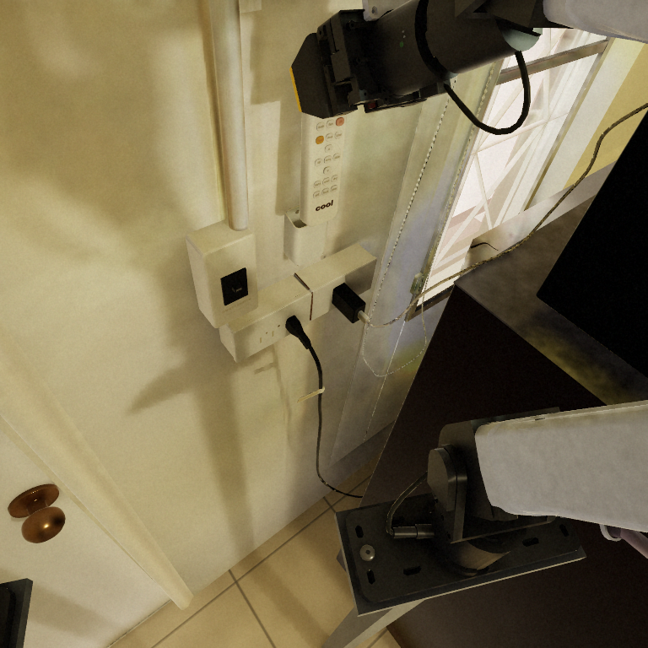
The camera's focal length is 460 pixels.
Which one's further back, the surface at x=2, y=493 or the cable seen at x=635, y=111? the surface at x=2, y=493
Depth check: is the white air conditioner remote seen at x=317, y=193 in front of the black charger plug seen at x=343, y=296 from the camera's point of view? yes
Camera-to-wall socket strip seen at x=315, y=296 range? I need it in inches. roughly 25.3in
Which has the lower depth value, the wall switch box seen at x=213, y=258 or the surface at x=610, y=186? the surface at x=610, y=186
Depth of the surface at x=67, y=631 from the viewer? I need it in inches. roughly 42.7in
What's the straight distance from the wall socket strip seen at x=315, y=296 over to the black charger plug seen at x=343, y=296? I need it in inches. roughly 1.6in
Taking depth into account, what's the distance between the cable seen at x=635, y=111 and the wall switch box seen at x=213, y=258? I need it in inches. roughly 16.0in
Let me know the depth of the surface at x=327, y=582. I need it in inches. roughly 59.8in
